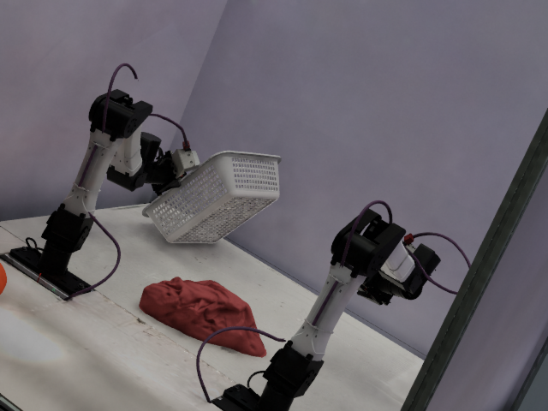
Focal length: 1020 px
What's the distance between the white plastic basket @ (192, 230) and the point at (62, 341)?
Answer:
roughly 0.77 meters
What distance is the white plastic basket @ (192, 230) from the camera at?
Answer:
I'd say 2.73 meters.
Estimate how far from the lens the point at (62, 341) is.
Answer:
2.01 meters, roughly.
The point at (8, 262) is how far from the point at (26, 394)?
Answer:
About 0.57 meters apart.
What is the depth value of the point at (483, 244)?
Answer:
Estimated at 1.46 meters.
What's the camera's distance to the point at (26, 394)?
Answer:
The point at (26, 394) sits about 1.79 meters away.
